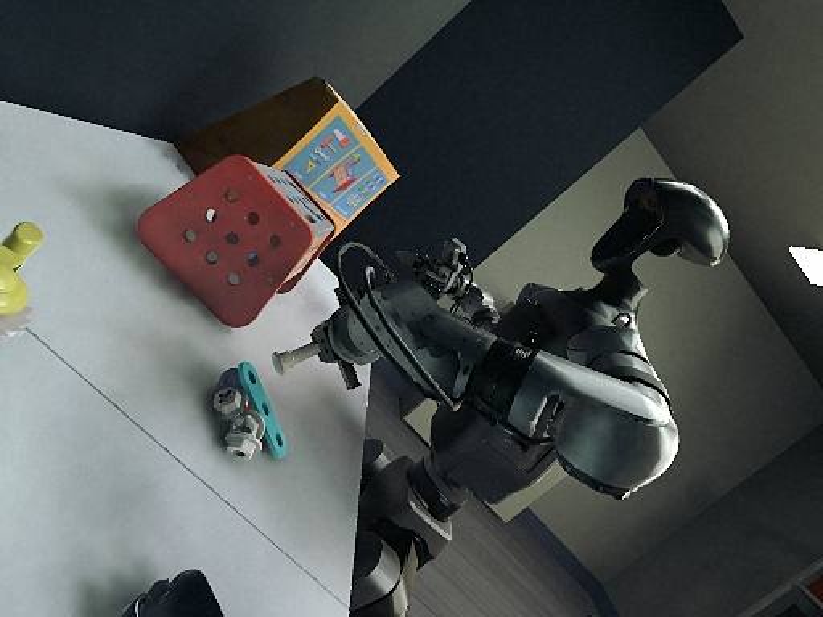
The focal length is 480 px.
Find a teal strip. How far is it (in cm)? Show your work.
Location: (254, 400)
Edges: (241, 361), (283, 456)
Size in pixels = sqrt((283 - 241)^2 + (456 - 361)^2) = 104 px
Physical size ≈ 10.4 cm
Depth = focal length * physical size / size in pixels = 480 * 10.4 / 104 = 48.0 cm
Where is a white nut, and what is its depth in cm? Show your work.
Location: (243, 442)
Edges: (228, 445), (262, 445)
Size in pixels = 262 - 228 = 34 px
Physical size ≈ 2.8 cm
Depth = focal length * physical size / size in pixels = 480 * 2.8 / 34 = 39.5 cm
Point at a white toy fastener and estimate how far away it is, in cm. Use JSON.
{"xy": [286, 363], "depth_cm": 52.7}
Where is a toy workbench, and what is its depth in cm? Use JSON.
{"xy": [270, 219], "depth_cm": 56.1}
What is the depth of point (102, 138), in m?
0.687
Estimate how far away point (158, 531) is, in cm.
31.0
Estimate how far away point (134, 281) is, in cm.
49.3
